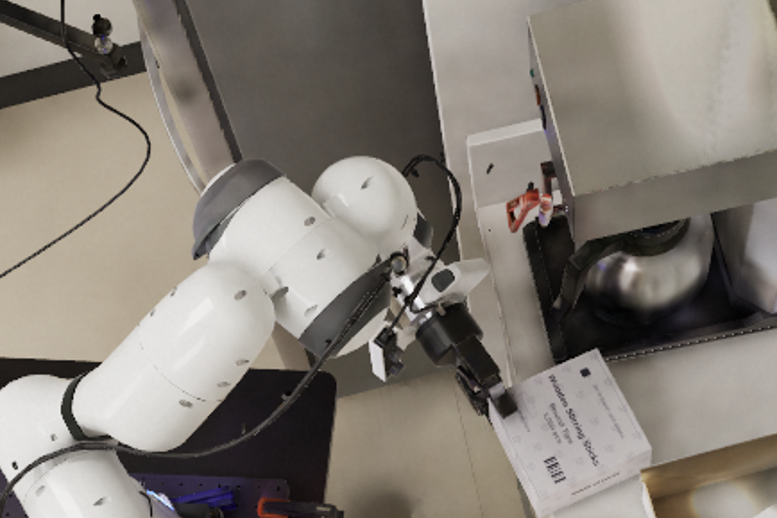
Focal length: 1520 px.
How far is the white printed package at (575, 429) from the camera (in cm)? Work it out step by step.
True size ≈ 15.6 cm
Opposite edges: (510, 462), (628, 403)
Apparent size = sqrt((628 - 510)^2 + (462 - 403)^2) = 132 px
Distance from the camera = focal length * true size / apparent size = 1520 * 15.6 / 132 = 179.6 cm
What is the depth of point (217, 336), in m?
1.410
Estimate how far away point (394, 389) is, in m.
2.891
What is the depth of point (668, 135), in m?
1.509
